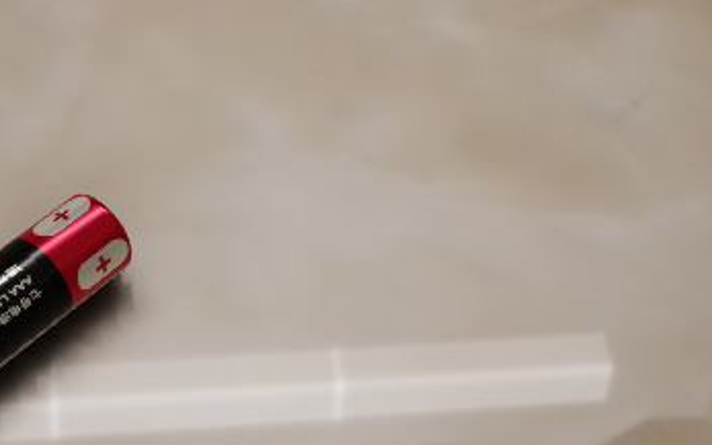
What is the distance between the camera and the black battery at <87, 232>?
roughly 149 mm
Estimate the camera's range to the surface at <419, 83>.
roughly 185 mm
What depth would a depth sensor at the camera report for the surface at <364, 325>?
roughly 159 mm
What's the depth of the surface at <520, 318> in this frame?
roughly 163 mm
